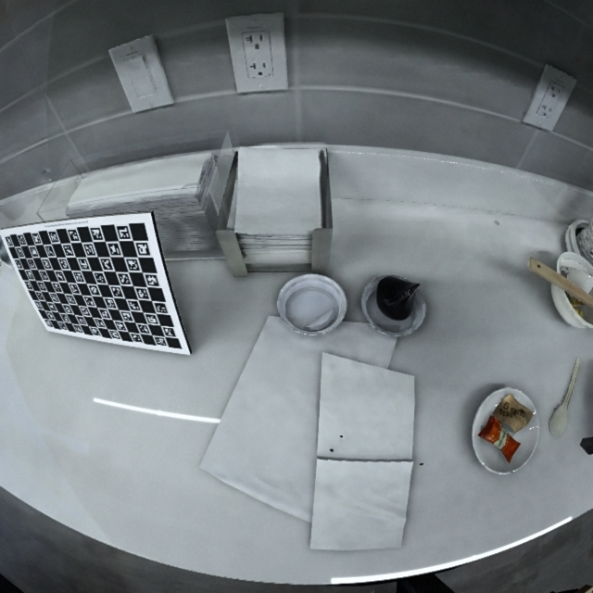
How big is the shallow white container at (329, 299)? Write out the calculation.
Physical span ≈ 9.4 cm
Edge pixels: (277, 304), (347, 304)
Span in the image = 347 − 277 = 70 px
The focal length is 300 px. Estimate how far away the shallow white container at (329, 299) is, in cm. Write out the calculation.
Distance = focal length × physical span / span in the image = 300 × 9.4 / 70 = 40.3 cm
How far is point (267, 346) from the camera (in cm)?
39.0
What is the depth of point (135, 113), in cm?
35.6
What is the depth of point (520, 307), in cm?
40.1
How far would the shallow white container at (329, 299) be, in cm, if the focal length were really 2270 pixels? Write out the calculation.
Distance = focal length × physical span / span in the image = 2270 × 9.4 / 70 = 304.8 cm
